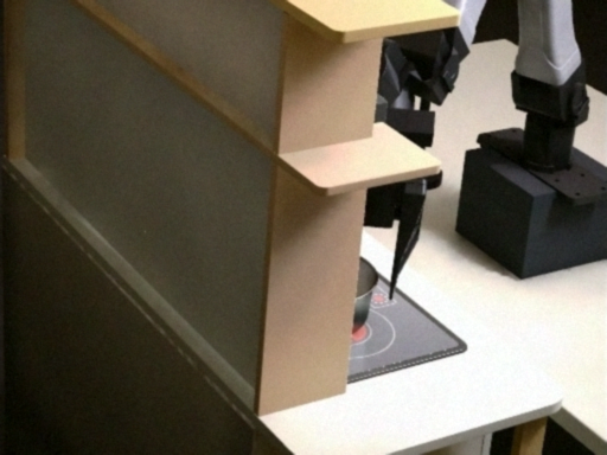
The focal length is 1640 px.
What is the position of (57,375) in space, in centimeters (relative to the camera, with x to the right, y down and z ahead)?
(-28.7, 17.2, 191.2)

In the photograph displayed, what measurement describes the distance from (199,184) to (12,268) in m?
0.508

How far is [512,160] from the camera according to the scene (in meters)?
2.037

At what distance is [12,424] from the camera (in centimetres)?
208.8

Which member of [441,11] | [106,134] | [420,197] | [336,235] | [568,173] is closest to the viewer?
[441,11]

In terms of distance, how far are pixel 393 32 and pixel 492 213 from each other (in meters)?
0.780

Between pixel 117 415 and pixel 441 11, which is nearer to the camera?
pixel 441 11

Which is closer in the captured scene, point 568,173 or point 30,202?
point 30,202

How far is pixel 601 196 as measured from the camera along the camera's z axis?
197.1cm

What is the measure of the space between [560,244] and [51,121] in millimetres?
639

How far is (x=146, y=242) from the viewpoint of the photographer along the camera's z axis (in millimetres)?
1682

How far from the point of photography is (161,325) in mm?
1639

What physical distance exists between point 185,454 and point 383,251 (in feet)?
1.078

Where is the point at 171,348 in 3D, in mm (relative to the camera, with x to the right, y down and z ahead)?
(-131, 120, 1620)

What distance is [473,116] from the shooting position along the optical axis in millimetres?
2457

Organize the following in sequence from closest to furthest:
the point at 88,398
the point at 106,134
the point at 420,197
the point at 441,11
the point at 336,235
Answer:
the point at 441,11 < the point at 336,235 < the point at 420,197 < the point at 106,134 < the point at 88,398

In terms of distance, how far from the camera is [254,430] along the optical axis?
149.7 cm

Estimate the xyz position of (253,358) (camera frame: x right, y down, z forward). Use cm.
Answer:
(-4.7, 12.2, 152.2)

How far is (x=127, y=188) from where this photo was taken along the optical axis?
1.698 m

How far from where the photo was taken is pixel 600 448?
5.643 feet

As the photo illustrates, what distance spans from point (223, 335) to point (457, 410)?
23.3 centimetres

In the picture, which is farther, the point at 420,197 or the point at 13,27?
the point at 13,27

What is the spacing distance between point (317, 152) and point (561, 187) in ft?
2.182
